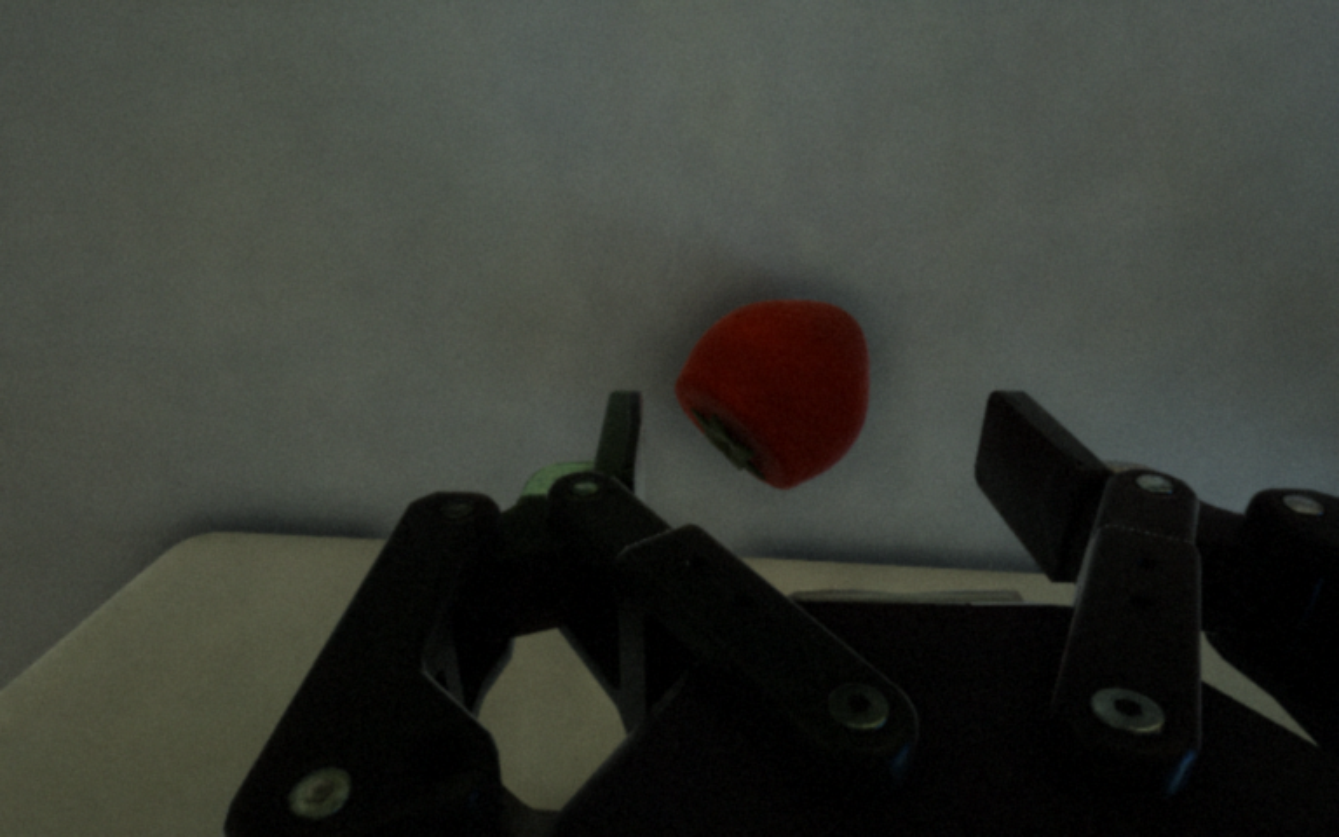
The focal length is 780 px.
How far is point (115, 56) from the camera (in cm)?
17.7
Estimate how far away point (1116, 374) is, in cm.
21.5
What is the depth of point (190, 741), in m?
0.156
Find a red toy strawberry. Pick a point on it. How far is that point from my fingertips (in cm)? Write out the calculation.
Where the fingertips would meet: at (807, 413), depth ≈ 17.2 cm
Red toy strawberry: at (804, 401), depth ≈ 16.8 cm
Forward = object depth − fingertip depth = 16.8 − 17.2 = -0.4 cm
Right of the fingertips ≈ -0.1 cm
Down from the fingertips ≈ -0.2 cm
Straight-line distance = √(forward² + right² + down²) = √((-0.4)² + (-0.1)² + (-0.2)²) = 0.5 cm
